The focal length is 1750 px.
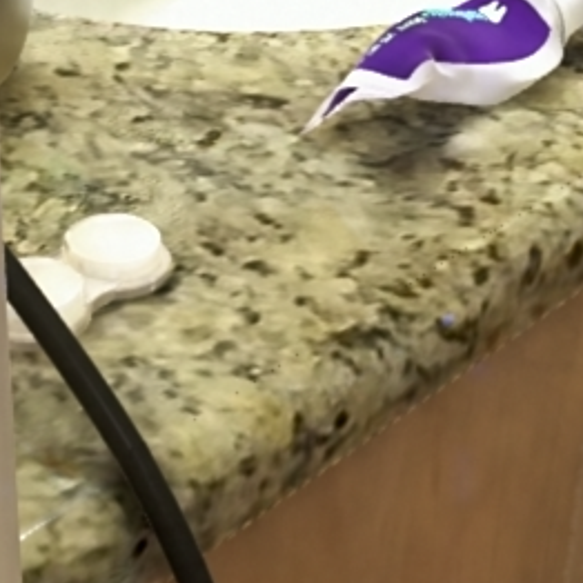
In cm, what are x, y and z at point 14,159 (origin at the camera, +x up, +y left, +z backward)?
(4.2, 8.7, -54.8)

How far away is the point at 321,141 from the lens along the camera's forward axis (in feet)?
1.849

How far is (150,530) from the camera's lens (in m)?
0.421

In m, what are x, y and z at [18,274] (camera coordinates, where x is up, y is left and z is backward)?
(0.004, 0.065, -0.418)

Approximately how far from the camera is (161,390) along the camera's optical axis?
17.71 inches

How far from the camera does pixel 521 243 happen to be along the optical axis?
1.705 ft

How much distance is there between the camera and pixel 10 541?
30.1 centimetres

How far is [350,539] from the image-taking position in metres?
0.564

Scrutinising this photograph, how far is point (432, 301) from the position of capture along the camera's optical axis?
1.616 ft

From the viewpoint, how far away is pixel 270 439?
44.8cm

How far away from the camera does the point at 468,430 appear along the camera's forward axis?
0.598 metres

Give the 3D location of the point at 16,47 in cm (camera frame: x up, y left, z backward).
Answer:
(8.0, 9.1, -57.2)
